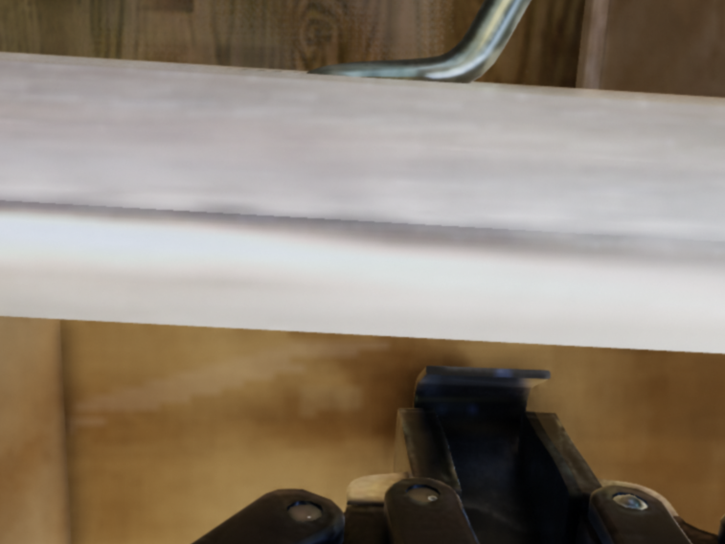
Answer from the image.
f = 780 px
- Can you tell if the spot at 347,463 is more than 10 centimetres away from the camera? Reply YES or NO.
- YES.
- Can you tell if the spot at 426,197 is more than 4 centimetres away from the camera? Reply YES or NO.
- YES.
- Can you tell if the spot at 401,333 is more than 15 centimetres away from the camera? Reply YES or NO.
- NO.
